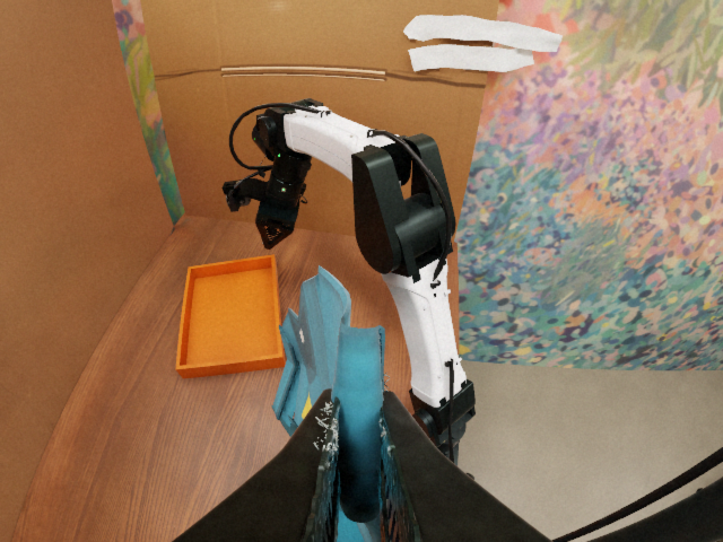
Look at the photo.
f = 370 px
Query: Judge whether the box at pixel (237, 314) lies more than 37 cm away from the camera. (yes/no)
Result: yes
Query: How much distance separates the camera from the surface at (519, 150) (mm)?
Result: 822 mm
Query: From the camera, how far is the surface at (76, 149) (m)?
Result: 0.549 m
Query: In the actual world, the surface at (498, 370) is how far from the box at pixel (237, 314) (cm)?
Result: 118.9 cm
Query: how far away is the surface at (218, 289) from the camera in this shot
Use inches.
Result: 32.0 in
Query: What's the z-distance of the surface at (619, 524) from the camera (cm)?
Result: 95.3 cm
